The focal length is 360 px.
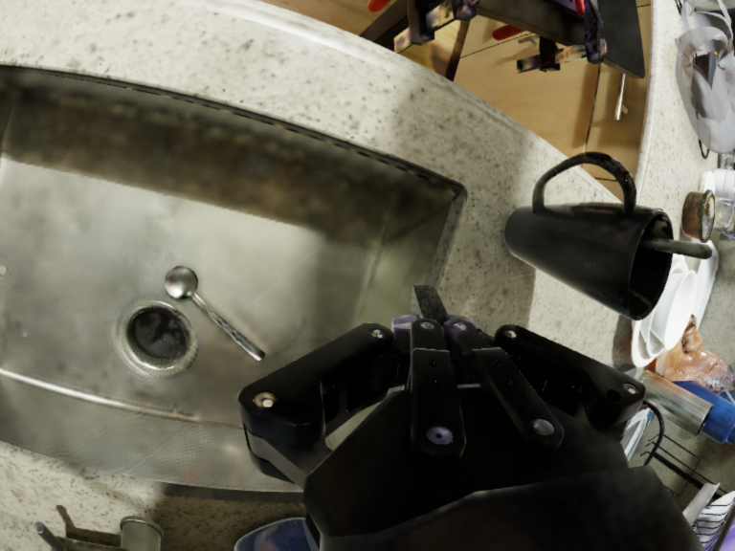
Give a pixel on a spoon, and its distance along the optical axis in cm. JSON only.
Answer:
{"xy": [179, 275], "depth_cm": 39.0}

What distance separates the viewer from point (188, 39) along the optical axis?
205 millimetres

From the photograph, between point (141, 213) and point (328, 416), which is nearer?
point (328, 416)

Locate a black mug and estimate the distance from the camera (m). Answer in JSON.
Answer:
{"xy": [582, 255], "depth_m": 0.243}

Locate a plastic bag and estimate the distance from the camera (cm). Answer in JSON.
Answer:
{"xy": [720, 105], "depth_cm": 39.1}

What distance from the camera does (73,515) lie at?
0.843 feet

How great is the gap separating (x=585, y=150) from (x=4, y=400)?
3.384ft

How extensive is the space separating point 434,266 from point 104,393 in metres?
0.460

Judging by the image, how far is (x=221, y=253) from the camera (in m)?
0.406

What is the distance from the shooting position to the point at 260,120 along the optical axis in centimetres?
25.9

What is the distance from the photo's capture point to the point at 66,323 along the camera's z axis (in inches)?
13.67

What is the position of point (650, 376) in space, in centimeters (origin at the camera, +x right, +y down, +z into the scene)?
(61.1, 21.8, 59.1)

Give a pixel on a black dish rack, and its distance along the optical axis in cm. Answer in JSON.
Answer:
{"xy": [710, 490], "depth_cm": 29.6}

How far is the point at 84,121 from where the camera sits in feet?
0.979

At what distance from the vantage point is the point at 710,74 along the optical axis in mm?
402

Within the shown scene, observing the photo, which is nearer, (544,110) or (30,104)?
(30,104)

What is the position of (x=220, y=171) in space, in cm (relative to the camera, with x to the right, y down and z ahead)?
(-16.8, -11.9, 37.9)

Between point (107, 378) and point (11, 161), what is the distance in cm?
31.1

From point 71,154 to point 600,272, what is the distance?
1.764 feet

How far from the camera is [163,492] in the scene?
11.75 inches

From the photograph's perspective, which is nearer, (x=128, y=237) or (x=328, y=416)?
(x=328, y=416)
